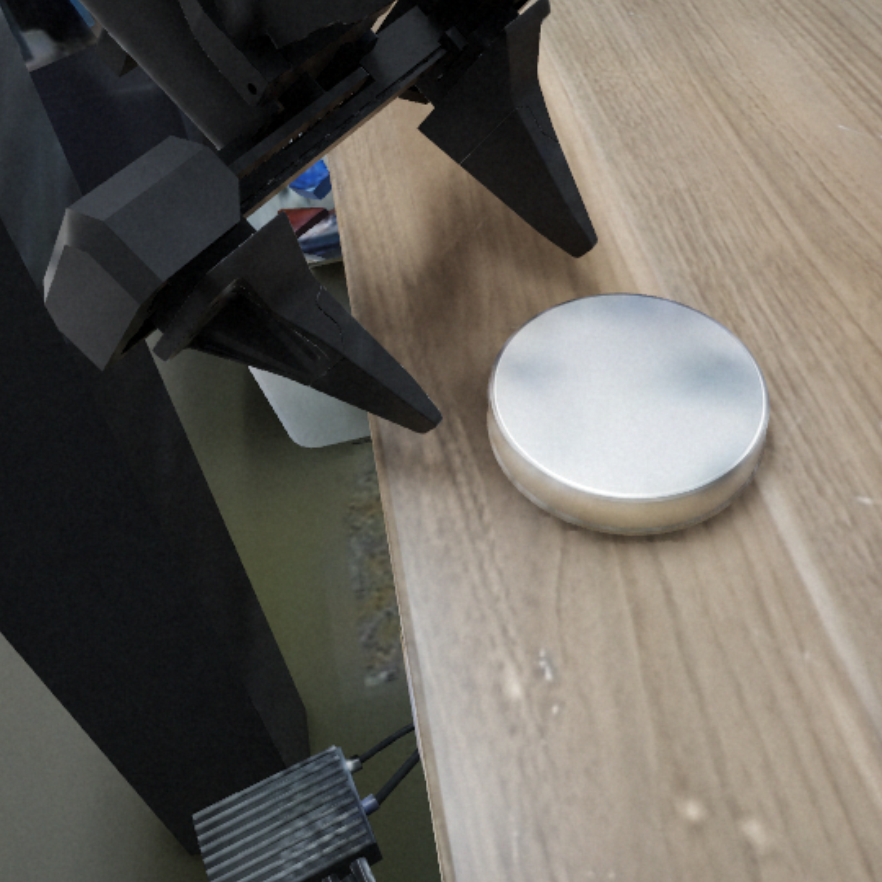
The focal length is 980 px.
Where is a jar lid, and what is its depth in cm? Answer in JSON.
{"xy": [644, 402], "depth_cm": 28.4}
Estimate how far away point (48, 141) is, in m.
0.568
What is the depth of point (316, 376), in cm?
27.5
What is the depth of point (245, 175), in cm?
26.2
